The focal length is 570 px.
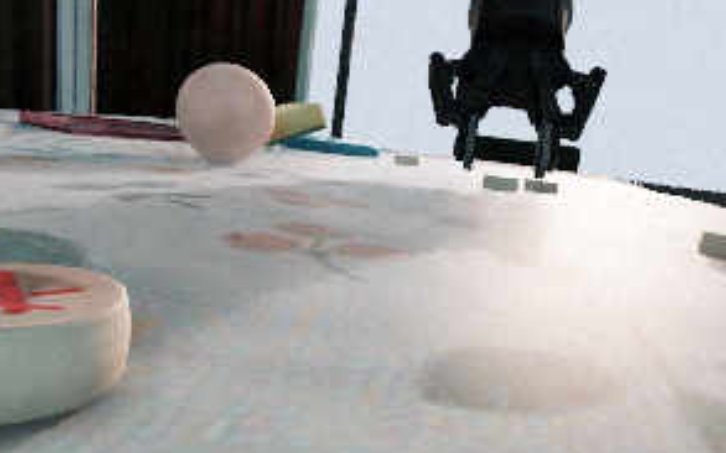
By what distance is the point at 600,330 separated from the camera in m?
0.111

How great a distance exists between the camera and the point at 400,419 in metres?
0.066

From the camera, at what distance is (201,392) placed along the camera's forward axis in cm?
6.7

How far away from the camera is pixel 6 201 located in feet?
0.518

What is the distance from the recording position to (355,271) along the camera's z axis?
13.3 centimetres

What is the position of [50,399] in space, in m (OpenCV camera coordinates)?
(-0.031, 0.018, 0.056)

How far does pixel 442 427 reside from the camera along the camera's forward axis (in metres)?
0.066

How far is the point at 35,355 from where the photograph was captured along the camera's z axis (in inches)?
2.13

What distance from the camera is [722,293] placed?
159 millimetres

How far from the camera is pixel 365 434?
0.203ft

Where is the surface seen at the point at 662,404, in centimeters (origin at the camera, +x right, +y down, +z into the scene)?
(4.2, 2.5, 8.0)
